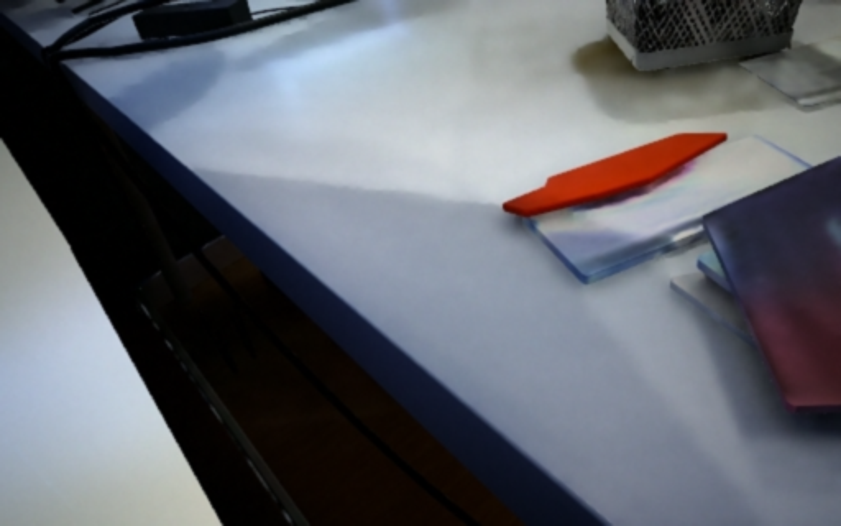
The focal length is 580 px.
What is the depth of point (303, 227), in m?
0.211
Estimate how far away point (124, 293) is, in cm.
134.9
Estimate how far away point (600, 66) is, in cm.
28.9
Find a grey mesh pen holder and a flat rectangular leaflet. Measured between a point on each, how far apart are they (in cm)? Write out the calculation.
Grey mesh pen holder: at (707, 48), depth: about 26.4 cm
Flat rectangular leaflet: at (710, 262), depth: about 15.0 cm
Difference across the image: about 11.2 cm
Depth difference = 26.4 - 15.0 = 11.4 cm
Total distance = sqrt(difference across the image^2 + depth difference^2) = sqrt(11.2^2 + 11.4^2) = 16.0 cm
